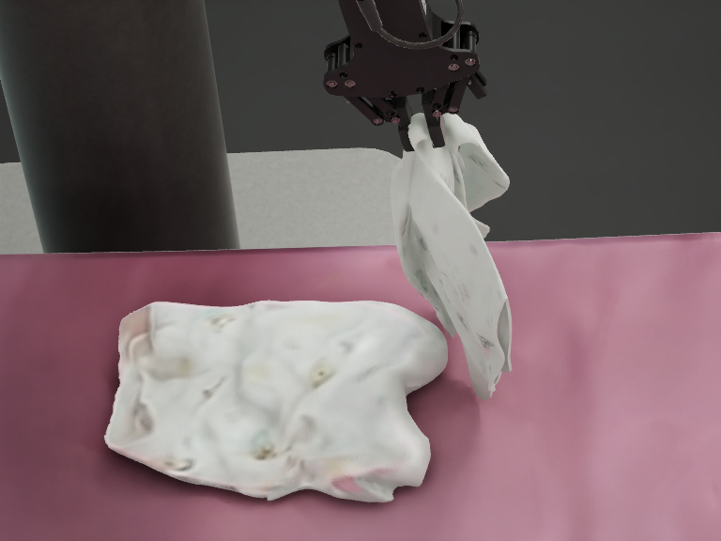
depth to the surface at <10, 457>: 1.53 m
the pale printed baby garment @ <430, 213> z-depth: 1.39 m
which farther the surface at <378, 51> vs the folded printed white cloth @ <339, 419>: the folded printed white cloth @ <339, 419>
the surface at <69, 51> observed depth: 1.72 m
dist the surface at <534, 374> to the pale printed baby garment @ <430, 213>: 0.22 m
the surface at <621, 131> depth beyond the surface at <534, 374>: 1.10 m
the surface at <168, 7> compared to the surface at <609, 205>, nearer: the surface at <168, 7>
